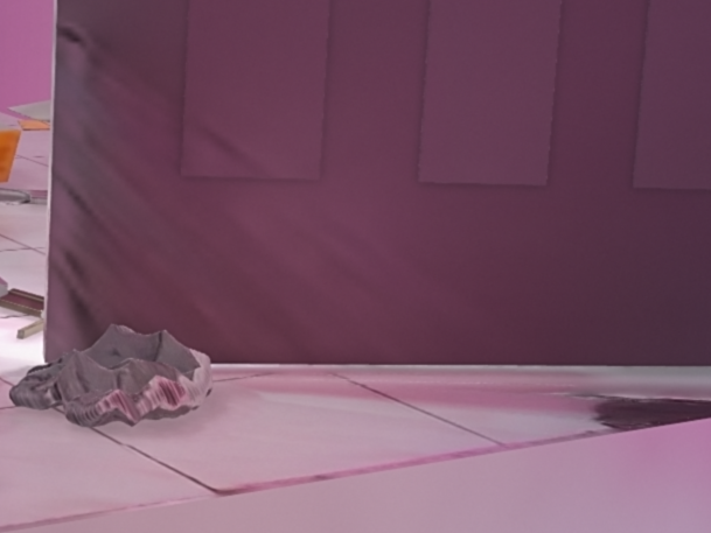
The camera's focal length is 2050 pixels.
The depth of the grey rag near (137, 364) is 1.8 metres.
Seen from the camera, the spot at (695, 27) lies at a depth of 2.0 metres.
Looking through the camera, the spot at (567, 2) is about 2.0 metres away.
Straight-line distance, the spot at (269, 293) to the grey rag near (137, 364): 0.2 metres.
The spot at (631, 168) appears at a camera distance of 2.0 metres.
